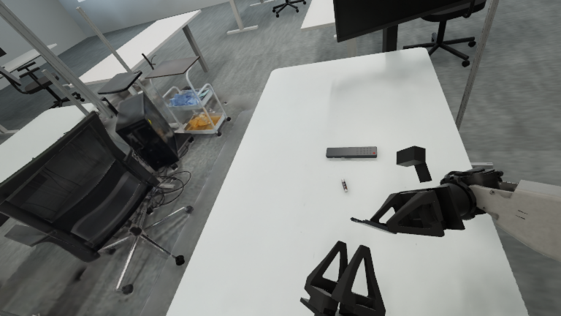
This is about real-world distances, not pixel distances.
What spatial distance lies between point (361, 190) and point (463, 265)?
265 millimetres

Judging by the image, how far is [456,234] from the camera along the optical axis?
0.552m

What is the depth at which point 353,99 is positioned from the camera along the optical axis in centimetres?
97.7

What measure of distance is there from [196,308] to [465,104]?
1.443m

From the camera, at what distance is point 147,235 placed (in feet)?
5.576

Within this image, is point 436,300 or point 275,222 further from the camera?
point 275,222

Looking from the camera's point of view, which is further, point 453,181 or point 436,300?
point 436,300

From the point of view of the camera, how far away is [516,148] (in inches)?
61.19

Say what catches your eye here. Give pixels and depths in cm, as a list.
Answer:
- dark grey remote control (347, 152): 78.0 cm

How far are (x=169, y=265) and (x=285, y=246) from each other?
4.308 ft

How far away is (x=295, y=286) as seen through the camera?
56.5 cm

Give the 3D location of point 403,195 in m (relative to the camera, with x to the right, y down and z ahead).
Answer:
(0.209, 0.064, 0.428)

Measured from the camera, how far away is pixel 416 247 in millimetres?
555

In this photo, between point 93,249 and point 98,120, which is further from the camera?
point 93,249

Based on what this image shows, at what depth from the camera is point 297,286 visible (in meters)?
0.564

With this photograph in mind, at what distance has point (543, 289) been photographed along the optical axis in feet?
3.521

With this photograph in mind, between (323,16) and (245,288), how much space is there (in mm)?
1955

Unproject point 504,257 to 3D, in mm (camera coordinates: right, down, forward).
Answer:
(446, 197, 502)
